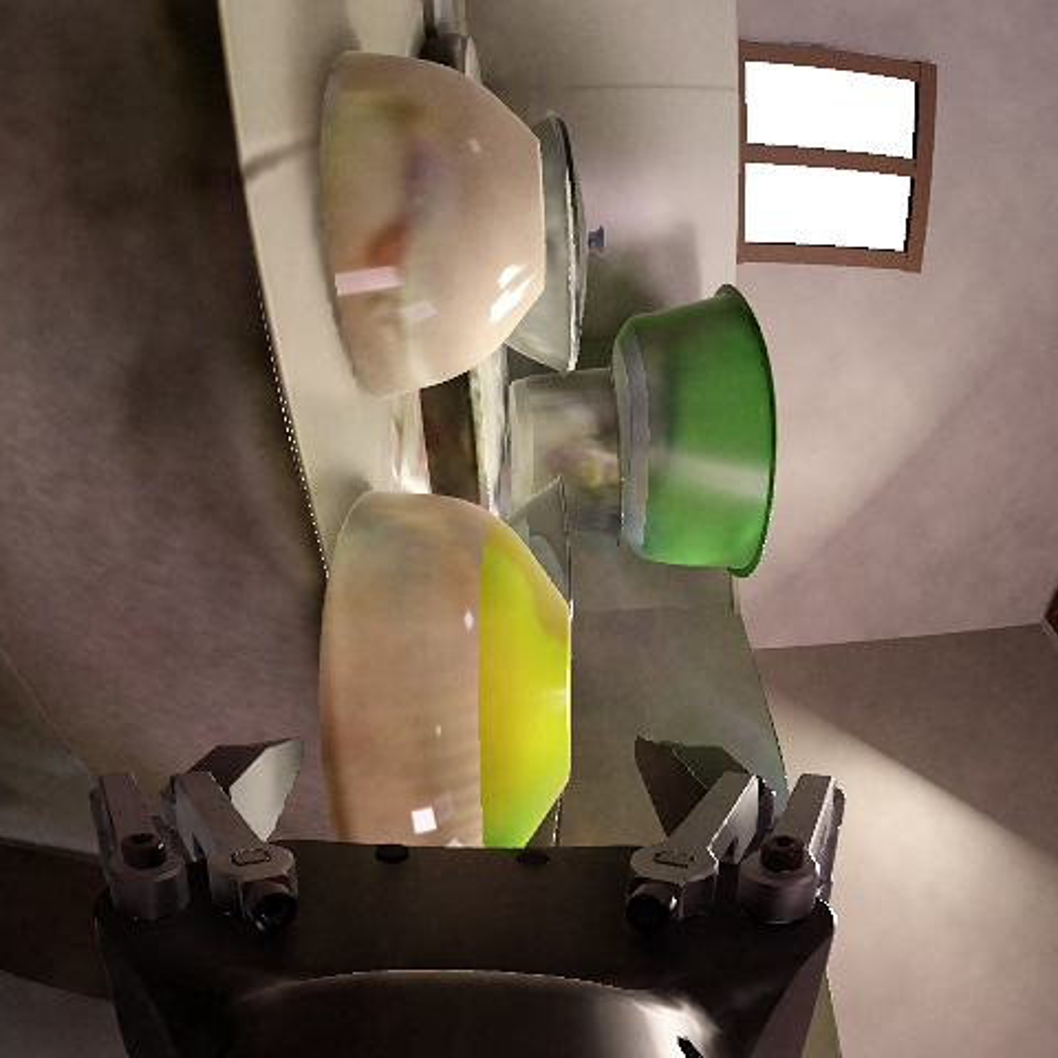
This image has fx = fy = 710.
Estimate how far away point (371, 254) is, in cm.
20.5
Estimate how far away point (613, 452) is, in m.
0.735
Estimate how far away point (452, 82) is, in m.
0.209
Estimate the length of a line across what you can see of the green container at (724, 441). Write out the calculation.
Actual span ≈ 29.6 cm
Opposite edges: (689, 302), (704, 566)
Span in pixels = sqrt((704 - 689)^2 + (566 - 302)^2) = 264 px
